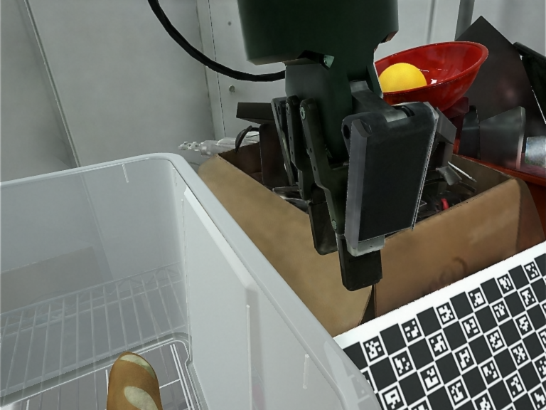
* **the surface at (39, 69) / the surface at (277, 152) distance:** 0.830m
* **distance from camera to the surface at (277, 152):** 0.498m
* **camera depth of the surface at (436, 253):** 0.326m
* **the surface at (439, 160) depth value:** 0.453m
